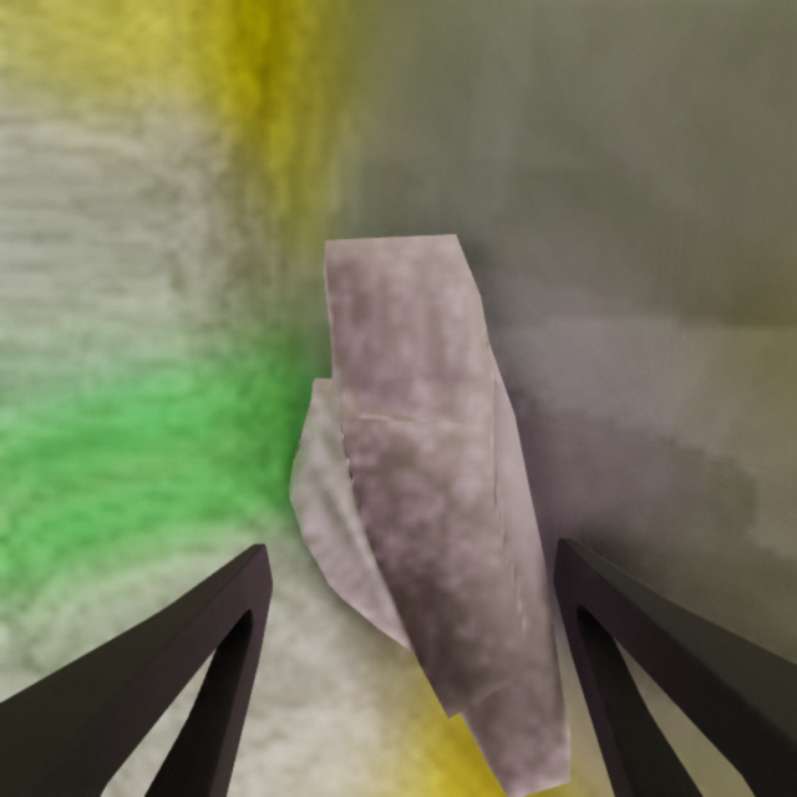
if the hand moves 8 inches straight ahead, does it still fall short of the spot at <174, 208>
Nope
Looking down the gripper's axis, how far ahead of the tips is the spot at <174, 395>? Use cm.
9.3 centimeters
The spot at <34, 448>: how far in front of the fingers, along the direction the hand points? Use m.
0.069 meters
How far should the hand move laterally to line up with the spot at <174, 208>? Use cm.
Left by 8.6 centimeters
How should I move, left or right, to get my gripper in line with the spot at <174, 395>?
Left
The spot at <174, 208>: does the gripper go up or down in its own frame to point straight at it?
Up
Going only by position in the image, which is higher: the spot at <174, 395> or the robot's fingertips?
The spot at <174, 395>
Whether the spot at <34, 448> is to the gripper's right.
Nope
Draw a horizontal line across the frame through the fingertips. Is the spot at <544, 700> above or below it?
Below
